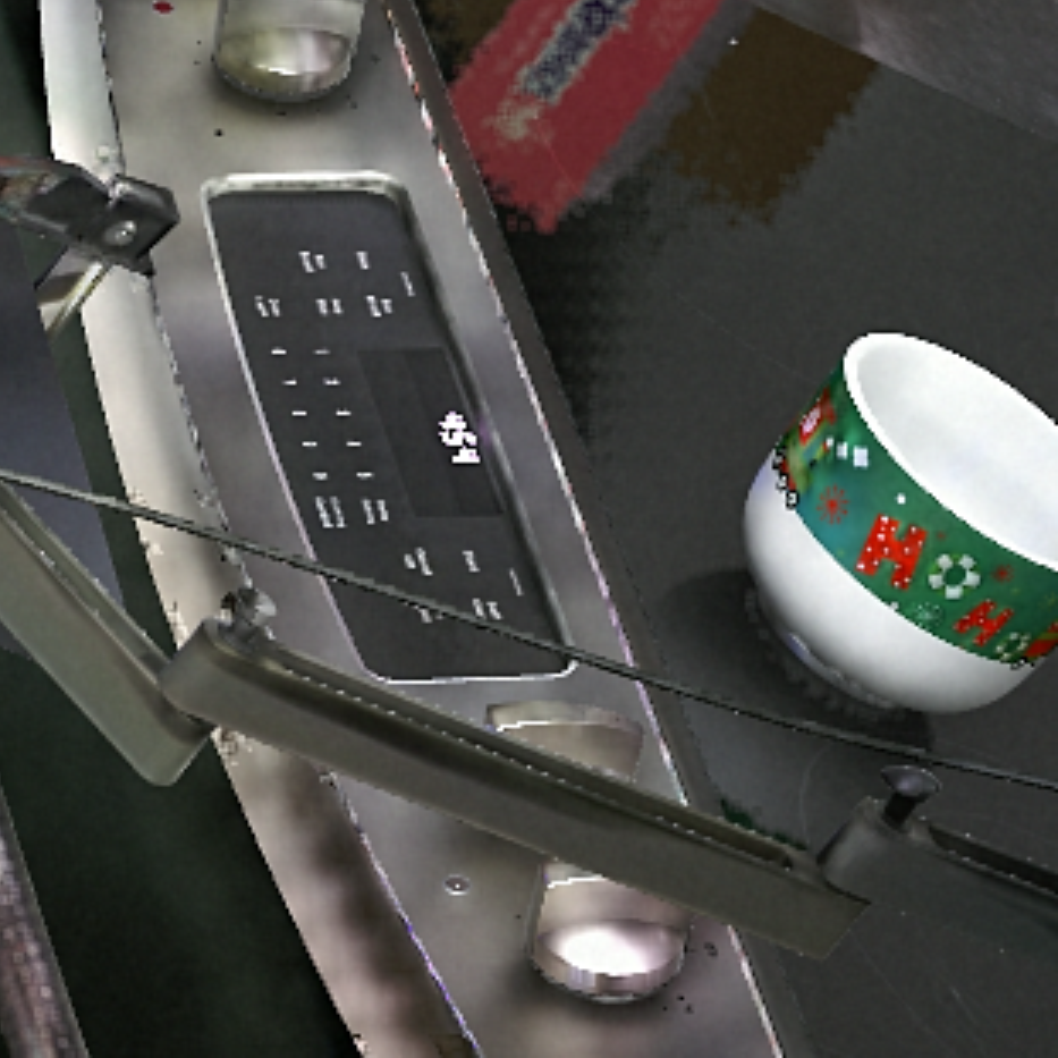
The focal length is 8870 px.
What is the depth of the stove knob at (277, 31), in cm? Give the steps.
Actual size ≈ 5.4 cm
Edges: (214, 21), (356, 44)
Apparent size = √((356 - 214)² + (44 - 21)²) = 144 px
Depth = focal length · actual size / apparent size = 8870 · 5.4 / 144 = 332.6 cm
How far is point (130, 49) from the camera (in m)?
3.25
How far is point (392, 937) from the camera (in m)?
2.86
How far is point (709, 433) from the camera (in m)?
3.16
